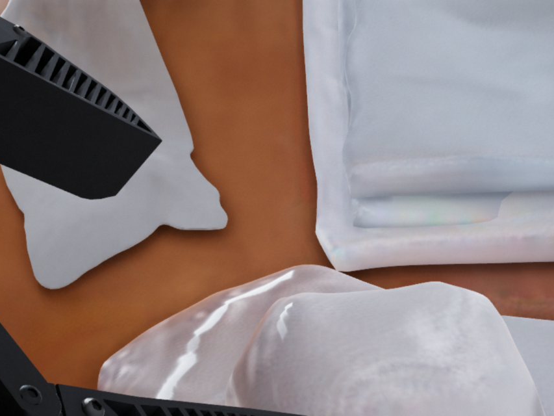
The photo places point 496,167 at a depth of 39.6cm.
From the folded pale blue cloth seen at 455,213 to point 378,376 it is 18.0cm.
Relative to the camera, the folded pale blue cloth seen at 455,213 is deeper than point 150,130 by 16.9cm.
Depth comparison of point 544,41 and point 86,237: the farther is point 544,41.
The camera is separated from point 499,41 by 48.7cm.
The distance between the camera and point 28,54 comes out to 21.9cm.
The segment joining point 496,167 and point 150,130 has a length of 22.2cm.
